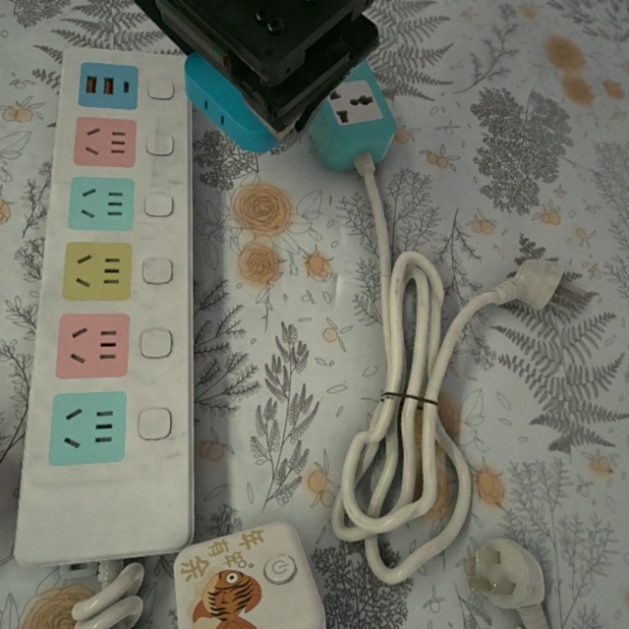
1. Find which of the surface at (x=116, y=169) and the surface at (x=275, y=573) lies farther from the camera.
The surface at (x=116, y=169)
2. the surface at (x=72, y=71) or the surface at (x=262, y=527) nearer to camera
The surface at (x=262, y=527)
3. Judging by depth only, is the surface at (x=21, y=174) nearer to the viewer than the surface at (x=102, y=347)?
Nope
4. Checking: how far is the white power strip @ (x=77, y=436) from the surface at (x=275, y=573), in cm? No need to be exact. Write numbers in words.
Twelve centimetres
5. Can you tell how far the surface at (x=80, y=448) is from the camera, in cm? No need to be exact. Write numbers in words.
Twenty-five centimetres
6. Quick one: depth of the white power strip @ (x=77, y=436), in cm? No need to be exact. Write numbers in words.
Twenty-five centimetres
